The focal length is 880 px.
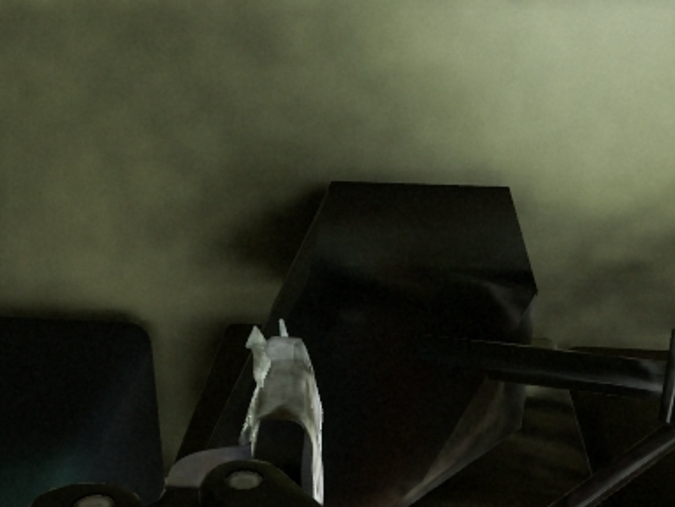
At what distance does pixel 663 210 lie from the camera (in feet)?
0.99

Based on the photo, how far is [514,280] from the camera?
238 millimetres

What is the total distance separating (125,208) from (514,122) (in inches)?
5.51

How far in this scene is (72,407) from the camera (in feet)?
0.91

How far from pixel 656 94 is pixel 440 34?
0.237ft

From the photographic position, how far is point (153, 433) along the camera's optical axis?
13.31 inches

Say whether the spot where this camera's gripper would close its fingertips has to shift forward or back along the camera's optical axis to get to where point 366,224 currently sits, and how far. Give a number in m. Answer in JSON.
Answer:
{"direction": "forward", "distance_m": 0.093}

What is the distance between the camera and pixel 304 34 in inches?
11.21

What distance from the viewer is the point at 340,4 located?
280mm

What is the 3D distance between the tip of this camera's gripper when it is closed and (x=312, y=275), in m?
0.08

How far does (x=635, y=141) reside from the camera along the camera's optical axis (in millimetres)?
292

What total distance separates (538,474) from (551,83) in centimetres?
12.3

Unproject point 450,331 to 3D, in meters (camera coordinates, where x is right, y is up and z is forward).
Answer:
(0.029, -0.020, 0.227)

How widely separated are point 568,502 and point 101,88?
0.652ft

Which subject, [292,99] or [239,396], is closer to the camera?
[239,396]

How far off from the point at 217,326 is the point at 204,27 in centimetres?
11.3

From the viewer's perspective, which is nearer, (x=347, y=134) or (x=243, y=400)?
(x=243, y=400)

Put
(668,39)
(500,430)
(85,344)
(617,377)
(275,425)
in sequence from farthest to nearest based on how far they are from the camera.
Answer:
(85,344)
(668,39)
(500,430)
(617,377)
(275,425)

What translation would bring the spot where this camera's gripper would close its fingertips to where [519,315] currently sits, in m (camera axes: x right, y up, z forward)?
(0.012, 0.007, 0.051)

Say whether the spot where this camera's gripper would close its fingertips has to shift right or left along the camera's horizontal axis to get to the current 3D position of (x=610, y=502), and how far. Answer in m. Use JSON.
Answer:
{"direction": "right", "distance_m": 0.042}

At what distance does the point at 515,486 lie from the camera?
0.25 metres

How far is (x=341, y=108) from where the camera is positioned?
0.966ft

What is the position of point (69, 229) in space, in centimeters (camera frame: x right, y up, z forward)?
(-9.9, 0.9, 32.2)

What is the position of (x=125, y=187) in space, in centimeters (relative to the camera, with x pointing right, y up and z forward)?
(-7.6, 2.4, 31.3)

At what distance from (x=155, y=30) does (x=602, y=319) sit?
186mm

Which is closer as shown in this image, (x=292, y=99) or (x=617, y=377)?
(x=617, y=377)

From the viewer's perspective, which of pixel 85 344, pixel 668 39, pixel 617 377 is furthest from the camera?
pixel 85 344
